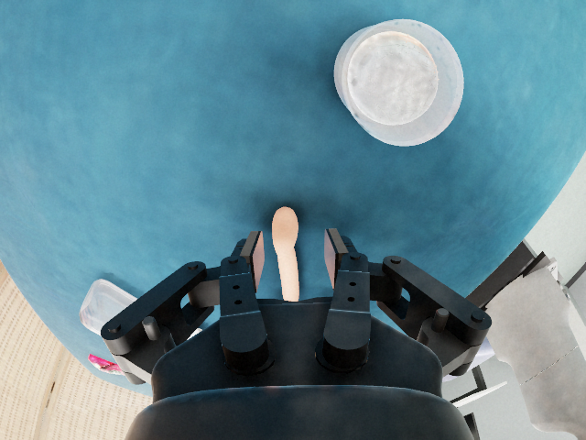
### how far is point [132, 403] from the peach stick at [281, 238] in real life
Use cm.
108.0 cm.

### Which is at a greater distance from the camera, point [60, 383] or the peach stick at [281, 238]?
Point [60, 383].

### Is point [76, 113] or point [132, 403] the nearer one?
Point [76, 113].

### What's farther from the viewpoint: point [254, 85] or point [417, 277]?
Point [254, 85].

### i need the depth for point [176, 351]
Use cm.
6.2 cm.

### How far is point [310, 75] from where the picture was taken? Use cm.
12.2 cm.

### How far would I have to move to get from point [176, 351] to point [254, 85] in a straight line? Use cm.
12.9 cm.

